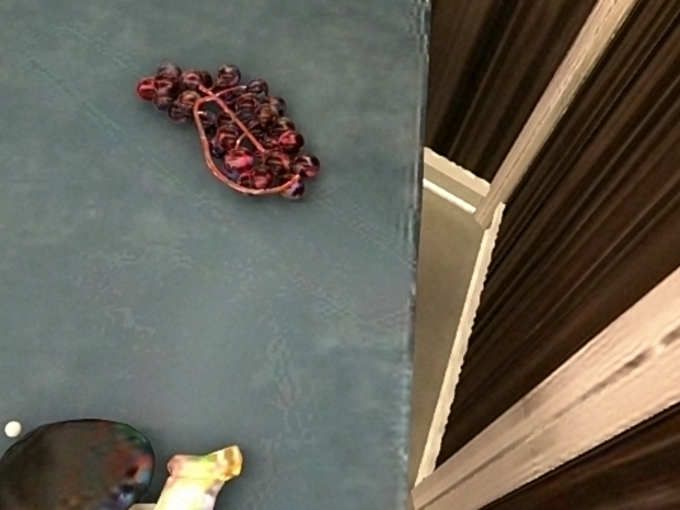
Pixel (57,425) is how far from the camera? -> 46.7 cm
Which is further off, pixel (289,146) or pixel (163,500)? -> pixel (289,146)
Pixel (138,447) is how far from the camera? -> 47.0 cm
depth of pixel (122,472) -> 45.4 cm
